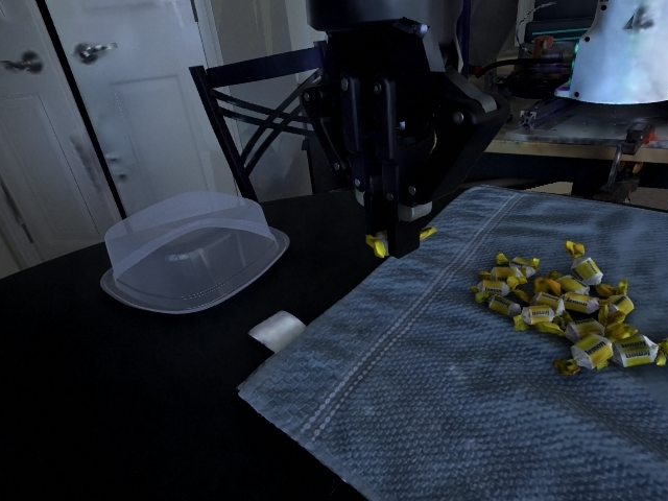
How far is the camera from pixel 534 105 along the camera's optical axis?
2.215ft

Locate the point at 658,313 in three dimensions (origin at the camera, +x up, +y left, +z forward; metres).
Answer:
(-0.046, -0.239, 0.313)

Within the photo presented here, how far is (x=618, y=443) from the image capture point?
0.224 m

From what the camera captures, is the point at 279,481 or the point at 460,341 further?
the point at 460,341

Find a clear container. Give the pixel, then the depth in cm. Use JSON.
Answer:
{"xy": [199, 241], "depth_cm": 38.5}

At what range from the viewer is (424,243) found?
0.434 m

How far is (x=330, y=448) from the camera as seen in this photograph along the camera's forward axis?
246 millimetres

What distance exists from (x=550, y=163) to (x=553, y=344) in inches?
20.15

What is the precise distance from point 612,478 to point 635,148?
0.442m

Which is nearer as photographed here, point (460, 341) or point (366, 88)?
point (366, 88)

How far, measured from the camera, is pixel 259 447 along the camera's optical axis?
10.25 inches

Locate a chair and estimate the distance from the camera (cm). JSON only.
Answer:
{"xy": [273, 66], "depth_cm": 120.5}

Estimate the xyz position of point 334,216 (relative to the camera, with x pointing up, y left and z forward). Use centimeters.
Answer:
(4.3, -0.1, 53.3)

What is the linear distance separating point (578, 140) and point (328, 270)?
0.437 meters

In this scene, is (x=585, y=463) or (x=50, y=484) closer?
(x=585, y=463)

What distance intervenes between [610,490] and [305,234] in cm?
36.3

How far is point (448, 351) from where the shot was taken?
30.3cm

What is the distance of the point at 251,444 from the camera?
0.263 meters

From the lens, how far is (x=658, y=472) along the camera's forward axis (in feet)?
0.689

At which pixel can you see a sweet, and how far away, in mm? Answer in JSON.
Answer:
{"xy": [376, 241], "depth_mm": 248}
